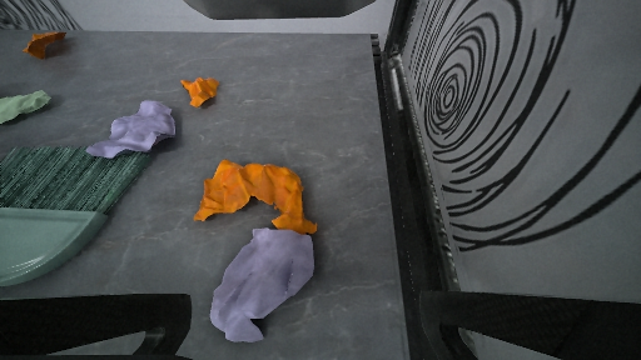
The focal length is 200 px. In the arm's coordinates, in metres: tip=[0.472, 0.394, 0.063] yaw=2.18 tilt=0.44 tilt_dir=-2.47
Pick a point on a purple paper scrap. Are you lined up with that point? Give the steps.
Purple paper scrap: pixel (262, 290)
Going straight down, the gripper lands at: (313, 310)
Error right in the picture ≈ -0.028 m
Error up in the picture ≈ 0.010 m
Picture right, in the arm's axes = (cos(yaw), sin(yaw)) = (cos(2.18), sin(2.18)) = (-0.572, 0.820)
Picture up, in the arm's axes = (-sin(yaw), cos(yaw)) = (-0.820, -0.572)
Move = error right · picture right + error up · picture up = -0.028 · (-0.572, 0.820) + 0.010 · (-0.820, -0.572) = (0.008, -0.029) m
Target = tip + move = (0.472, 0.394) + (0.008, -0.029) = (0.480, 0.365) m
Distance to move = √(0.008² + (-0.029)²) = 0.030 m
Lined up (within 0.02 m)? 0.030 ≥ 0.02, so no
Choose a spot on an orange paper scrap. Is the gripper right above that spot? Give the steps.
Orange paper scrap: pixel (233, 191)
Going straight down, the gripper lands at: (313, 310)
Error right in the picture ≈ -0.062 m
Error up in the picture ≈ 0.076 m
Picture right, in the arm's axes = (cos(yaw), sin(yaw)) = (cos(2.18), sin(2.18)) = (-0.572, 0.820)
Picture up, in the arm's axes = (-sin(yaw), cos(yaw)) = (-0.820, -0.572)
Move = error right · picture right + error up · picture up = -0.062 · (-0.572, 0.820) + 0.076 · (-0.820, -0.572) = (-0.027, -0.094) m
Target = tip + move = (0.472, 0.394) + (-0.027, -0.094) = (0.445, 0.300) m
Distance to move = √((-0.027)² + (-0.094)²) = 0.098 m
Lined up (within 0.02 m)? 0.098 ≥ 0.02, so no
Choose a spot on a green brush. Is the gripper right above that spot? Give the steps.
Green brush: pixel (48, 223)
Going straight down, the gripper lands at: (313, 310)
Error right in the picture ≈ -0.197 m
Error up in the picture ≈ 0.055 m
Picture right, in the arm's axes = (cos(yaw), sin(yaw)) = (cos(2.18), sin(2.18)) = (-0.572, 0.820)
Picture up, in the arm's axes = (-sin(yaw), cos(yaw)) = (-0.820, -0.572)
Move = error right · picture right + error up · picture up = -0.197 · (-0.572, 0.820) + 0.055 · (-0.820, -0.572) = (0.068, -0.193) m
Target = tip + move = (0.472, 0.394) + (0.068, -0.193) = (0.540, 0.201) m
Distance to move = √(0.068² + (-0.193)²) = 0.205 m
Lined up (within 0.02 m)? 0.205 ≥ 0.02, so no
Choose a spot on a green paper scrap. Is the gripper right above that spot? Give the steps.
Green paper scrap: pixel (30, 100)
Going straight down, the gripper lands at: (313, 310)
Error right in the picture ≈ -0.331 m
Error up in the picture ≈ 0.203 m
Picture right, in the arm's axes = (cos(yaw), sin(yaw)) = (cos(2.18), sin(2.18)) = (-0.572, 0.820)
Picture up, in the arm's axes = (-sin(yaw), cos(yaw)) = (-0.820, -0.572)
Move = error right · picture right + error up · picture up = -0.331 · (-0.572, 0.820) + 0.203 · (-0.820, -0.572) = (0.023, -0.388) m
Target = tip + move = (0.472, 0.394) + (0.023, -0.388) = (0.495, 0.006) m
Distance to move = √(0.023² + (-0.388)²) = 0.389 m
Lined up (within 0.02 m)? 0.389 ≥ 0.02, so no
